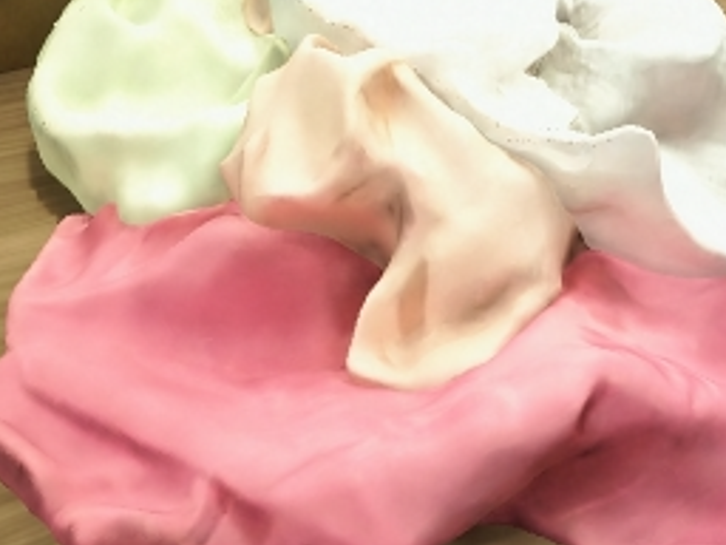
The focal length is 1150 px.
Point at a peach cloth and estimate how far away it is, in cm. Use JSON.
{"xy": [423, 163], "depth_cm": 33.9}
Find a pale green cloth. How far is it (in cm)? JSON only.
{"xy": [185, 58], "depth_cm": 45.0}
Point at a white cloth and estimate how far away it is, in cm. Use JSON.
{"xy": [670, 103], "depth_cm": 39.2}
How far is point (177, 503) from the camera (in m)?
0.317
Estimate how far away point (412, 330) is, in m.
0.344
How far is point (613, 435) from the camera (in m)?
0.313
